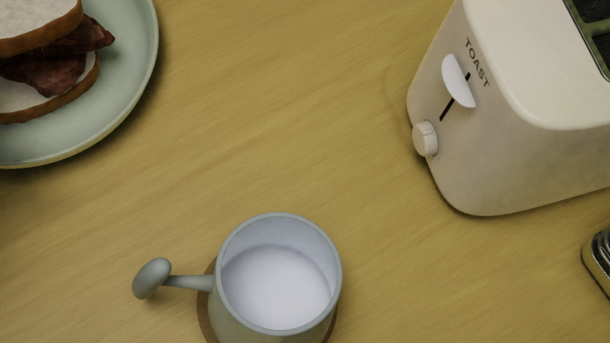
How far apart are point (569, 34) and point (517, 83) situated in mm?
51

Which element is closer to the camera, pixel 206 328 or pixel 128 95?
pixel 206 328

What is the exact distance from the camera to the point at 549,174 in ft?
1.67

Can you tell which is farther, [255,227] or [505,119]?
[255,227]

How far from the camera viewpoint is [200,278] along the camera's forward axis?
1.595ft

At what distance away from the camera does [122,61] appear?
60.4 cm

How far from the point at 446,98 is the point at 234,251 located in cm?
18.1

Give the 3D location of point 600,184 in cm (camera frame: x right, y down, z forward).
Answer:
(22.4, 1.0, 57.7)

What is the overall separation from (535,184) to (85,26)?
1.131 ft

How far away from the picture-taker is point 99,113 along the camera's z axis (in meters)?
0.58

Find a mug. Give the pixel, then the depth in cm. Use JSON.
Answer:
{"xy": [262, 299], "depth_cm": 54.1}

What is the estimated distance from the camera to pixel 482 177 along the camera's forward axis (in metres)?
0.52

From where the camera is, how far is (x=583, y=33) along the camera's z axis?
18.44 inches

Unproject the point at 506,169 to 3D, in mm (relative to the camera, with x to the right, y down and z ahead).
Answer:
(131, -1, 497)

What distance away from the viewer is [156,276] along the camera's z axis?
0.46 meters

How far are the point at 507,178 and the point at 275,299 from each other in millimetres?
182

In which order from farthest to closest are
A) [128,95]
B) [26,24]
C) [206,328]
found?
[128,95] → [206,328] → [26,24]

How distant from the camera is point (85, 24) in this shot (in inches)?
22.34
